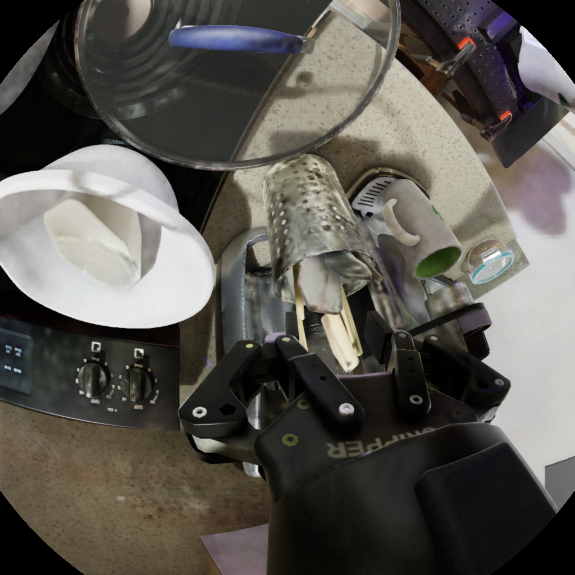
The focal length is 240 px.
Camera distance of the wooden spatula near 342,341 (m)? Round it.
0.31 m
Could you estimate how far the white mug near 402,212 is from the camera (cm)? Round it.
31 cm
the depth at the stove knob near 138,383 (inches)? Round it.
11 in
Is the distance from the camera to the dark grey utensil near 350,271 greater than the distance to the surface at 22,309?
No
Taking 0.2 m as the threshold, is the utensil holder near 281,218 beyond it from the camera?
Yes
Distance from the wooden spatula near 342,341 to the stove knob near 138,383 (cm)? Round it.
29 cm
